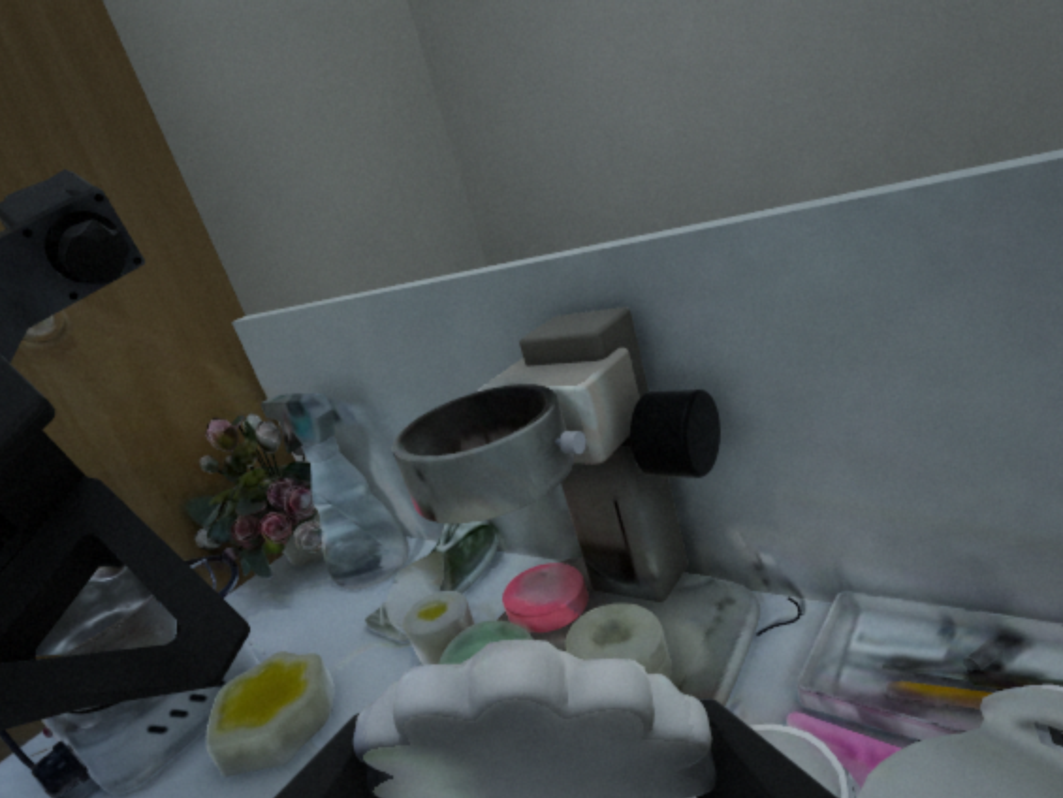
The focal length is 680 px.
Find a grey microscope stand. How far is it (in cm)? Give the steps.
Pixel: (616, 497)
Opposite edges: (494, 377), (746, 653)
Apparent size = sqrt((746 - 494)^2 + (653 - 377)^2) = 374 px
True size: about 23.0 cm
Distance from the camera = focal length * true size / apparent size = 680 * 23.0 / 374 = 41.8 cm
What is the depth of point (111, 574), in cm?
53.8
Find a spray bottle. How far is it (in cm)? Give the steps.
Pixel: (349, 548)
Opposite edges: (287, 395), (380, 581)
Apparent size = sqrt((380 - 287)^2 + (581 - 395)^2) = 208 px
True size: about 18.8 cm
Distance from the camera = focal length * true size / apparent size = 680 * 18.8 / 208 = 61.5 cm
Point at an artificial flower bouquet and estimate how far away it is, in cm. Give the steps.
Pixel: (249, 512)
Opposite edges: (235, 419), (265, 577)
Apparent size = sqrt((265 - 235)^2 + (577 - 419)^2) = 161 px
True size: about 15.8 cm
Distance from the camera = focal length * true size / apparent size = 680 * 15.8 / 161 = 66.7 cm
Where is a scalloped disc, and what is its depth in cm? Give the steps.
Pixel: (448, 757)
Opposite edges: (354, 744), (710, 735)
Apparent size = sqrt((710 - 354)^2 + (744 - 735)^2) = 356 px
True size: about 4.4 cm
Distance from the camera = focal length * true size / apparent size = 680 * 4.4 / 356 = 8.4 cm
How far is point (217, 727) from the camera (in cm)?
46.6
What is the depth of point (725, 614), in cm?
42.9
